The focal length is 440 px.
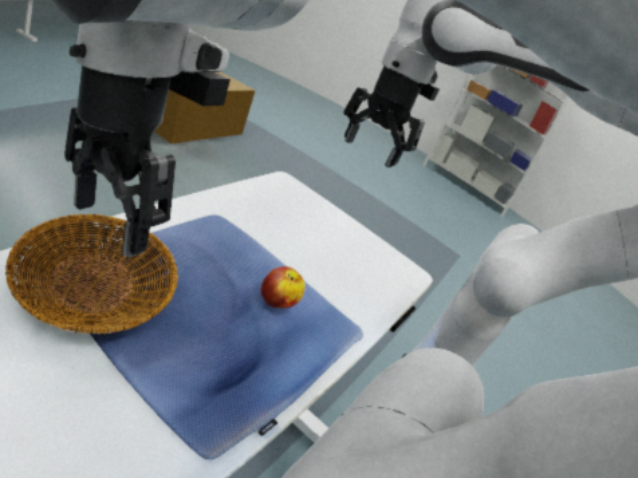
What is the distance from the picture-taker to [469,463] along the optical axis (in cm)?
20.8

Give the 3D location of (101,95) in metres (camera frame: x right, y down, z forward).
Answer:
(-0.159, -0.110, 0.284)

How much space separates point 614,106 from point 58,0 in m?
0.64

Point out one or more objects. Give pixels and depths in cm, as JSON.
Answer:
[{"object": "apple", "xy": [282, 295], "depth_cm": 74.2}, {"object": "basket", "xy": [74, 276], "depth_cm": 64.7}]

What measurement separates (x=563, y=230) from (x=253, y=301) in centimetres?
54.3

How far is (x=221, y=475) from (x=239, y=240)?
52.3 cm

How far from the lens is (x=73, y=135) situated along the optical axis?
35.9cm

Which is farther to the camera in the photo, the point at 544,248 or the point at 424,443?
the point at 544,248

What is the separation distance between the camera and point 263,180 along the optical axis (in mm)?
1201

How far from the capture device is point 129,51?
0.872 feet

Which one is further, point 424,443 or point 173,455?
point 173,455

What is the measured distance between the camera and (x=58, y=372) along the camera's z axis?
0.51 m

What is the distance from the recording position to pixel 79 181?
376 mm

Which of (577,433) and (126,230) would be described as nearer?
(577,433)

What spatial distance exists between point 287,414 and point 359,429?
1.237 ft

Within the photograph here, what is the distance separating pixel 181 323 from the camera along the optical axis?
0.67 meters

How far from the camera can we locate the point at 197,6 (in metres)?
0.19

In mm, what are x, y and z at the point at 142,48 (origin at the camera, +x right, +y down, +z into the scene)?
(-120, -136, 269)
